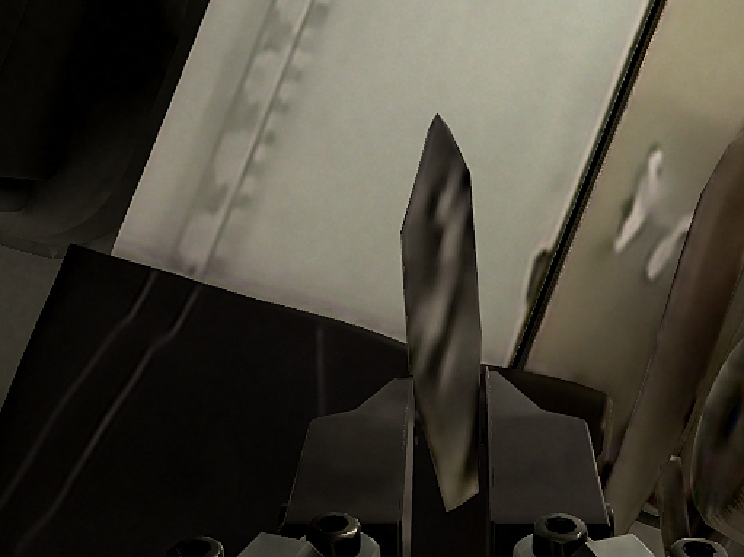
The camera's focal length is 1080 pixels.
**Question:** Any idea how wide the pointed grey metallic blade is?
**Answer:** It's about 1.2 cm across.

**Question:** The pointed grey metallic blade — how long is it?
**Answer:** That's around 5.9 cm.

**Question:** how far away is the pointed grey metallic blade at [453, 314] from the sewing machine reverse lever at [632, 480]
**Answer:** 9.2 cm or so.

